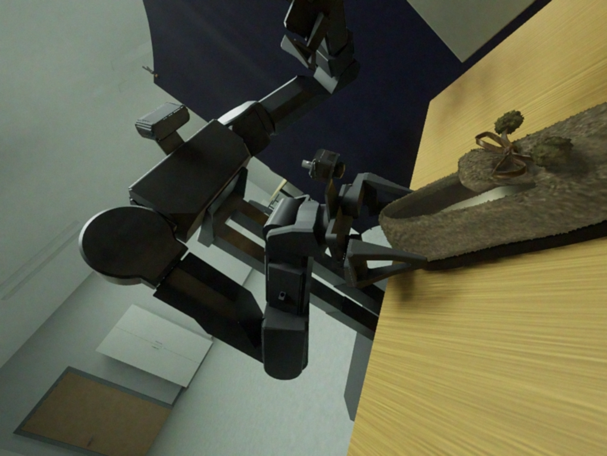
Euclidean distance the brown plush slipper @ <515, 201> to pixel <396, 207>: 0.115 meters
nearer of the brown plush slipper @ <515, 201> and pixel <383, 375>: the brown plush slipper @ <515, 201>
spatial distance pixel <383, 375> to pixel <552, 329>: 0.154 meters
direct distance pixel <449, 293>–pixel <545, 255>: 0.083 meters
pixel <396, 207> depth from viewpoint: 0.275 meters
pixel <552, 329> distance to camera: 0.155 meters
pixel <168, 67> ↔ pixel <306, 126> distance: 1.027 meters
